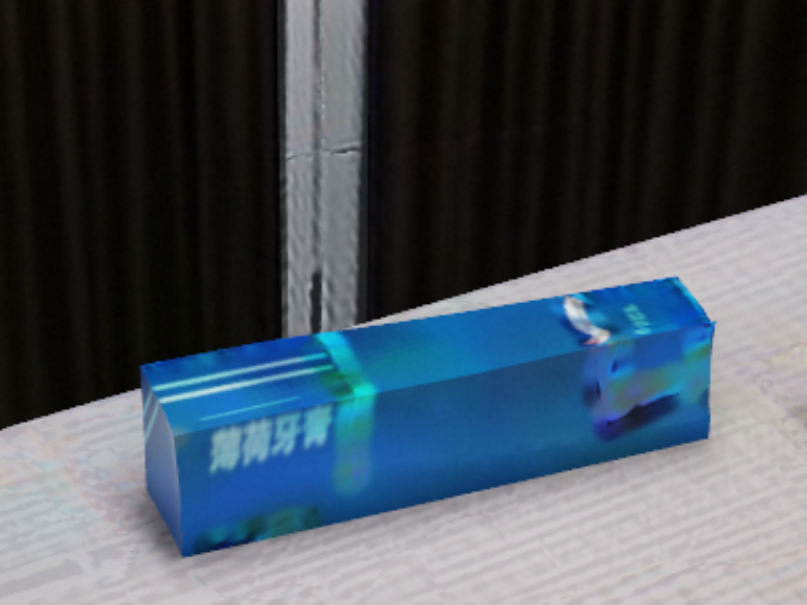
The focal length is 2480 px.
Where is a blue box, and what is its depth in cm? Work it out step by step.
Pixel: (476, 372)
Edges: (145, 465), (712, 351)
Size in the image = √((712 - 145)² + (465 - 351)²) = 578 px
Actual size ≈ 20.5 cm
Depth = focal length · actual size / size in the image = 2480 · 20.5 / 578 = 88.0 cm
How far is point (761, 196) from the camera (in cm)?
141.7
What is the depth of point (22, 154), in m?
1.193
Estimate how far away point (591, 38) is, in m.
1.354
